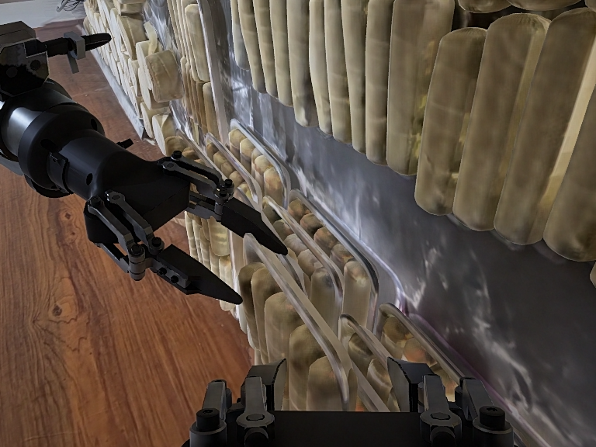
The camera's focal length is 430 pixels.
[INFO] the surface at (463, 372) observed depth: 294 mm
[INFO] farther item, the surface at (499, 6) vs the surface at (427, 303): the surface at (427, 303)
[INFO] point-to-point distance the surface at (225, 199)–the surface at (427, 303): 165 mm
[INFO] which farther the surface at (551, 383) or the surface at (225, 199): the surface at (225, 199)
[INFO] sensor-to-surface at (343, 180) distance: 355 mm
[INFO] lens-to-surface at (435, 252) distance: 279 mm
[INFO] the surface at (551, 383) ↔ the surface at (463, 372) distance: 70 mm
